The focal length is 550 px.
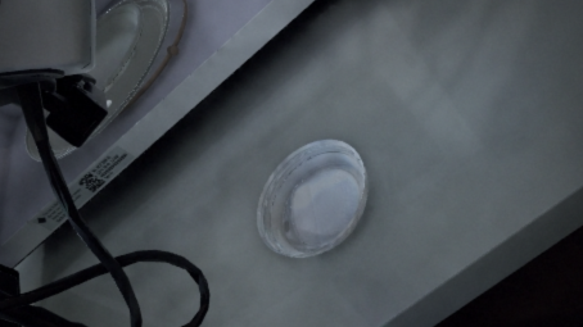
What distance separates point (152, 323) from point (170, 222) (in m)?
0.096

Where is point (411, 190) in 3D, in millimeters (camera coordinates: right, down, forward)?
(80, 18, 364)

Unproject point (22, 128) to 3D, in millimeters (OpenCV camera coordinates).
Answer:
(-355, -46, 726)

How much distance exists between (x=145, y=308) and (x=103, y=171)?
6.35 inches

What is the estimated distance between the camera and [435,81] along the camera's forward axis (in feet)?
1.312

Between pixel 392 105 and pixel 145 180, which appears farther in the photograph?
pixel 145 180

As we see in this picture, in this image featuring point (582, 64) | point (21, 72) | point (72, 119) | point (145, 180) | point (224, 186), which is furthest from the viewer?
point (145, 180)

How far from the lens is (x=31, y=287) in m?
0.608

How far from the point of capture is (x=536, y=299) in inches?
14.97

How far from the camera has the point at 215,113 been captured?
0.562 metres

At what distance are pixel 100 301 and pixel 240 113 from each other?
221mm

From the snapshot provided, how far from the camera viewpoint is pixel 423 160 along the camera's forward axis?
1.215 ft

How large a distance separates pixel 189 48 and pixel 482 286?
36.4cm

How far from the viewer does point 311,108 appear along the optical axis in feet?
1.547

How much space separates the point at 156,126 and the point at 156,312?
0.602 feet

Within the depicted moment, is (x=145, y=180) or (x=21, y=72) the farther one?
(x=145, y=180)

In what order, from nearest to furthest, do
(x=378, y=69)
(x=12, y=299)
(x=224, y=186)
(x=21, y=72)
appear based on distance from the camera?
(x=21, y=72)
(x=12, y=299)
(x=378, y=69)
(x=224, y=186)

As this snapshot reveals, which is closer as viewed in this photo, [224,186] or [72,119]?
[72,119]

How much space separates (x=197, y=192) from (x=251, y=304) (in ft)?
0.479

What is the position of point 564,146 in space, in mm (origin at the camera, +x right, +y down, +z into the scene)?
(158, -10, 314)

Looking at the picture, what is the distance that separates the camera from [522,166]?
0.324m

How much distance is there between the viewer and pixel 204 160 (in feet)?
1.736

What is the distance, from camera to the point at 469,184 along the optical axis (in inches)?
13.38
